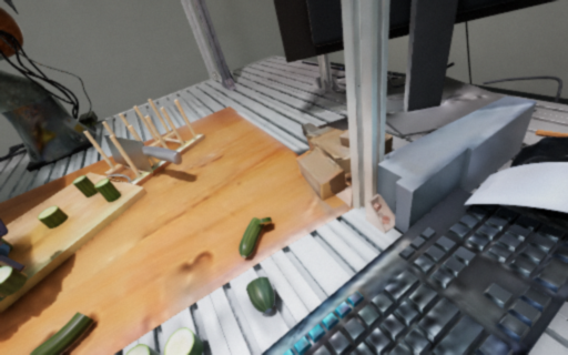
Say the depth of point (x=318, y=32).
roughly 48.3 cm
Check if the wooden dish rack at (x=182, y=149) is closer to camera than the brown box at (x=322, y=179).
no
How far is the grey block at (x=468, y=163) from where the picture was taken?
roughly 31.4 cm
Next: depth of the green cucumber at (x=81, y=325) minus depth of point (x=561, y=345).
roughly 7.8 cm
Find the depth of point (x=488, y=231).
roughly 27.7 cm
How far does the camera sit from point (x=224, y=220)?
roughly 41.1 cm
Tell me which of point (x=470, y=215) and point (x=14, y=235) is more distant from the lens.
point (x=14, y=235)
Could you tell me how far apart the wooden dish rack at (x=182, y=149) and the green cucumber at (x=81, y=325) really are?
roughly 40.8 cm
